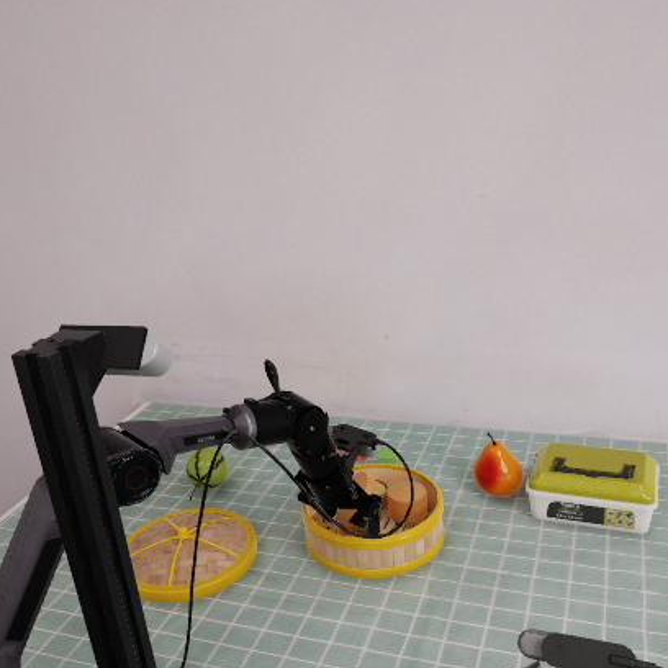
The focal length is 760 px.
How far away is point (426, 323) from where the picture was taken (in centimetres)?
145.0

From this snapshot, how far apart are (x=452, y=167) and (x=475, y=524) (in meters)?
0.606

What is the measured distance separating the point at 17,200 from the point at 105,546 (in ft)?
4.456

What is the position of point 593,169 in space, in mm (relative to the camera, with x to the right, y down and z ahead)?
(421, -265, 1260)

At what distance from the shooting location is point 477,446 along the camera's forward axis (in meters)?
1.414

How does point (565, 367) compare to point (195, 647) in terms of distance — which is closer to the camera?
point (195, 647)

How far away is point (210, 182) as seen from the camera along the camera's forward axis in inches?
58.98

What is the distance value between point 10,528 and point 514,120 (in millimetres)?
1099

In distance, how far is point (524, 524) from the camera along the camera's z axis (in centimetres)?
116.9

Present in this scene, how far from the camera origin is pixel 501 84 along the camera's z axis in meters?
1.261

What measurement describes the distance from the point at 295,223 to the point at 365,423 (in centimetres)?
42.5

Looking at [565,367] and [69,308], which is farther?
[69,308]

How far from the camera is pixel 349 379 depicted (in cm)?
155.0

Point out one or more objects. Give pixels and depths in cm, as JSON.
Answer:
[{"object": "orange red pear", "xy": [493, 460], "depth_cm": 122.6}, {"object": "green lidded storage box", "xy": [564, 495], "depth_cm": 113.5}]

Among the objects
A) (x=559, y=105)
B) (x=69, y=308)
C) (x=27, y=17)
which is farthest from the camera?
(x=69, y=308)

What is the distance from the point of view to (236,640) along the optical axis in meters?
0.976

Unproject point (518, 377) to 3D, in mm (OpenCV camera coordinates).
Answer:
(345, 83, 1427)

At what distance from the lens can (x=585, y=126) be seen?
1242mm
